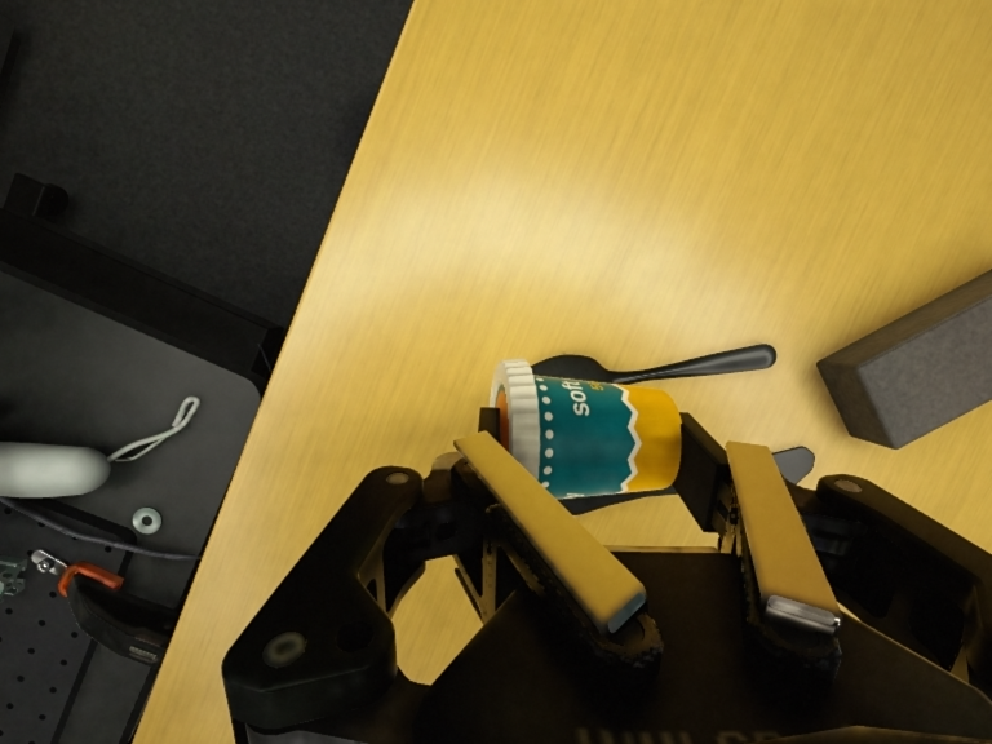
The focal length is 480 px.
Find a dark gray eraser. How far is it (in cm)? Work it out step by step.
Location: (908, 399)
Edge pixels: (901, 316), (955, 418)
Size in the image = √((955 - 901)² + (418 - 316)²) = 115 px
Actual size ≈ 5.9 cm
Depth = focal length × actual size / size in the image = 480 × 5.9 / 115 = 24.6 cm
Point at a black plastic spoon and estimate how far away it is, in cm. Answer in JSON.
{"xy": [584, 364], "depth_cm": 26.2}
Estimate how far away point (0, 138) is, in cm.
119.3
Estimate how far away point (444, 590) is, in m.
0.280
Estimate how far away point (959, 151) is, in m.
0.264
